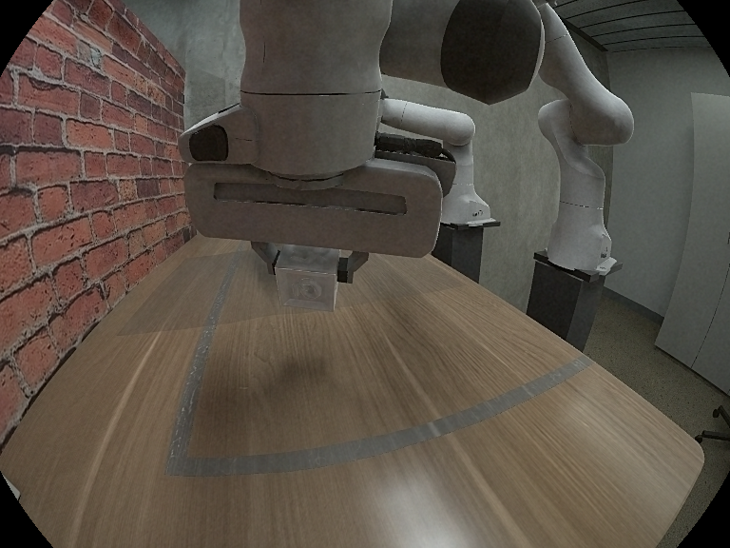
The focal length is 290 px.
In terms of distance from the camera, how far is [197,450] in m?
0.188

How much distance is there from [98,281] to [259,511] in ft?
1.806

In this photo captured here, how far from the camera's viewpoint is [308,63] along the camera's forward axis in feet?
0.358

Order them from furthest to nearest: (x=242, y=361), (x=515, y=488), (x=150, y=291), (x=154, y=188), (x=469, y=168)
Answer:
(x=469, y=168) > (x=154, y=188) > (x=150, y=291) > (x=242, y=361) > (x=515, y=488)

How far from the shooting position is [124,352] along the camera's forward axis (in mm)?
310

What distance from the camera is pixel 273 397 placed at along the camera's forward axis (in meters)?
0.260

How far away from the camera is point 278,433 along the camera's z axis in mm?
217

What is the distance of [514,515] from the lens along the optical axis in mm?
128

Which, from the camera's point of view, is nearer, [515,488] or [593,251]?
[515,488]

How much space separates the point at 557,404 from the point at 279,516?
0.262 m

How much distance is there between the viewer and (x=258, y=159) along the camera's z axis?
0.149 metres

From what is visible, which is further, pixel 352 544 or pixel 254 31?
pixel 352 544

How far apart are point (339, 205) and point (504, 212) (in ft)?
5.838

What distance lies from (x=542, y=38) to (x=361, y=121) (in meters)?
0.136

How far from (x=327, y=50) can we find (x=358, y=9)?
2.6 centimetres

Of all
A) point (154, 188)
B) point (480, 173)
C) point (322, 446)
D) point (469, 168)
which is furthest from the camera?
point (480, 173)

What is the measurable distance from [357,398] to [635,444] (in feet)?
0.922

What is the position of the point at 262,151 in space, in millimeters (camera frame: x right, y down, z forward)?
(-57, -68, 143)

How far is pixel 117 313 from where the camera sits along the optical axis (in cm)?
42.4

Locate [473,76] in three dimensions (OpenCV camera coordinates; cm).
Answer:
(6.9, -12.5, 14.2)

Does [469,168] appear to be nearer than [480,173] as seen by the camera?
Yes

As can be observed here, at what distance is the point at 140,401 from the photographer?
230 mm

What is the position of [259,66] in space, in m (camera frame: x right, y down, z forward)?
(-0.054, -0.106, 0.112)
